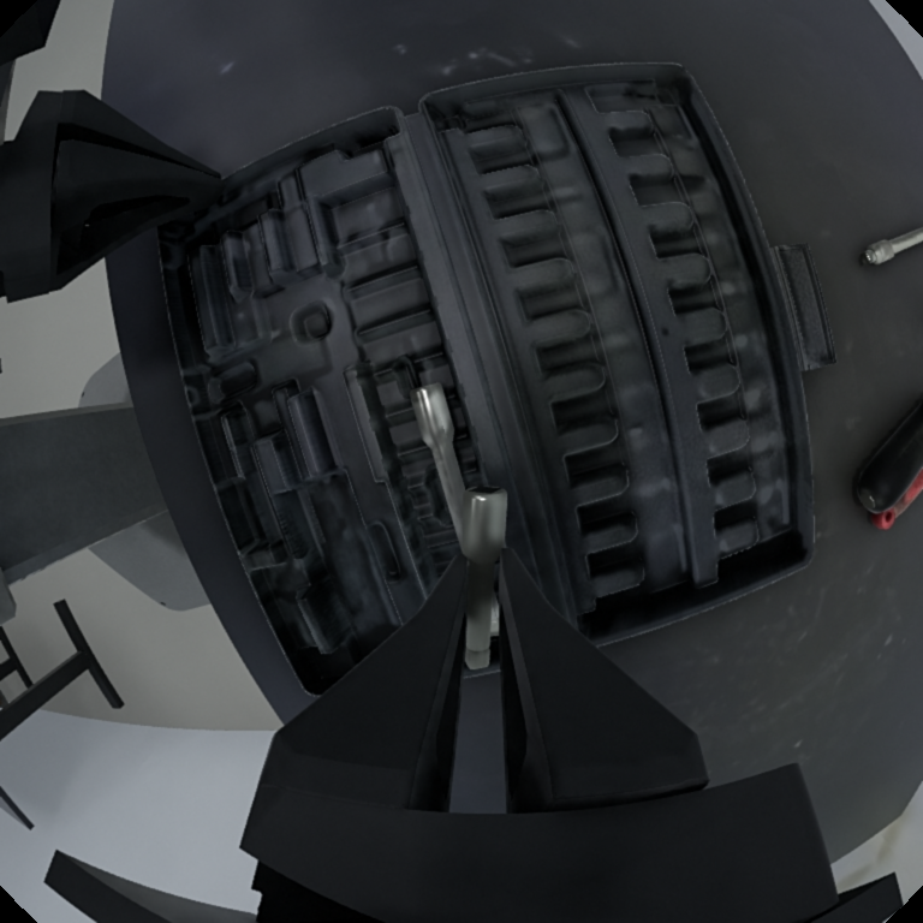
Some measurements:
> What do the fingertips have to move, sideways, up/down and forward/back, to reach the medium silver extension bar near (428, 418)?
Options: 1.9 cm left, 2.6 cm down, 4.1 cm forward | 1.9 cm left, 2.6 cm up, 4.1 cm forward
1.9 cm left, 2.6 cm up, 4.1 cm forward
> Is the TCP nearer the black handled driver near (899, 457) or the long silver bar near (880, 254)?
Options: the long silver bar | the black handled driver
the black handled driver
